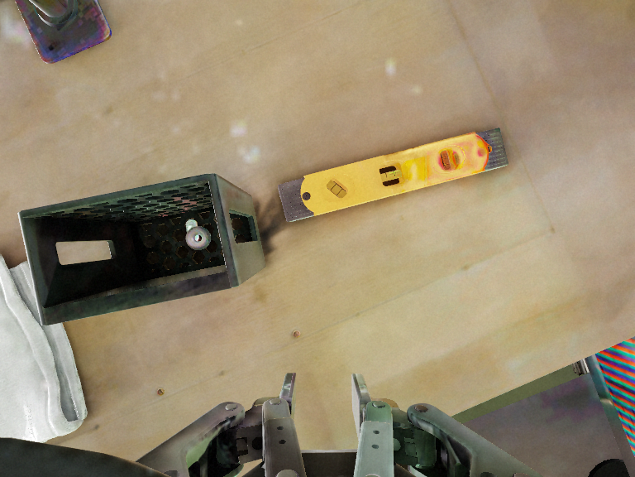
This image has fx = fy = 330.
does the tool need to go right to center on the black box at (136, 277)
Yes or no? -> No
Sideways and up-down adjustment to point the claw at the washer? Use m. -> Adjust 0.128 metres left and 0.087 metres up.
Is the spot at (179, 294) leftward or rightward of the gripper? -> The answer is left.
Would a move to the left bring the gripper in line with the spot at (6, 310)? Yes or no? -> Yes
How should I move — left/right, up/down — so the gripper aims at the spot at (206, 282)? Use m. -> Move 0.078 metres left and 0.061 metres up to align with the spot at (206, 282).
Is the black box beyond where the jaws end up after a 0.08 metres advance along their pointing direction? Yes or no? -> Yes
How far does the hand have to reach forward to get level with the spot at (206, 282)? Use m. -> Roughly 0.023 metres ahead of the tips.
